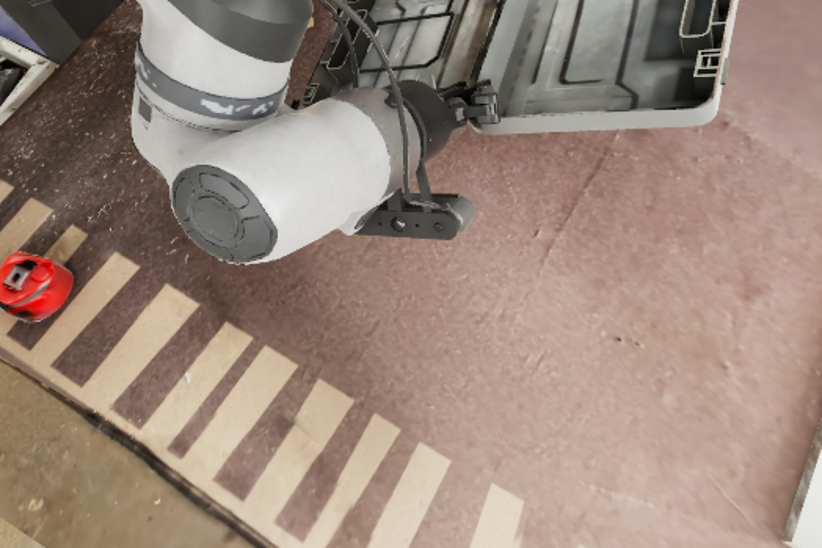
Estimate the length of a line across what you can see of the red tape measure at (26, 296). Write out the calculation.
Real span: about 7.5 cm
Edges: (15, 318), (46, 257)
Apparent span = sqrt((46 - 15)^2 + (318 - 257)^2) = 68 px
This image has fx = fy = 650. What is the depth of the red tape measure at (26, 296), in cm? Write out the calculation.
Depth = focal length * real span / apparent span = 650 * 7.5 / 68 = 71.7 cm
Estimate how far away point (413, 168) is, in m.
0.517
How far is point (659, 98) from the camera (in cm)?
60.2
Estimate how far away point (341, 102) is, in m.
0.473
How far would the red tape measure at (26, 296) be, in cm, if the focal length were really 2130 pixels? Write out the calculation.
Depth = focal length * real span / apparent span = 2130 * 7.5 / 68 = 234.9 cm
